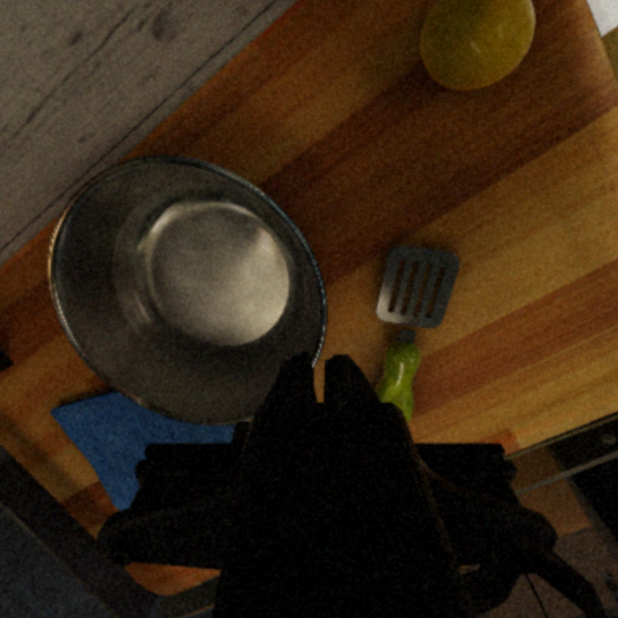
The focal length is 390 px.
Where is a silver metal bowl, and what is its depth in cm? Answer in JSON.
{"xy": [144, 290], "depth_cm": 21.0}
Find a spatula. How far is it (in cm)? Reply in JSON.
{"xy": [447, 260], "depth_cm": 18.0}
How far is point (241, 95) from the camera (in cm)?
17.5
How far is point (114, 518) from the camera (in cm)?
8.6
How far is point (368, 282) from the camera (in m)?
0.196
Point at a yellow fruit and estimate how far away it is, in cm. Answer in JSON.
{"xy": [482, 3], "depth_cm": 12.4}
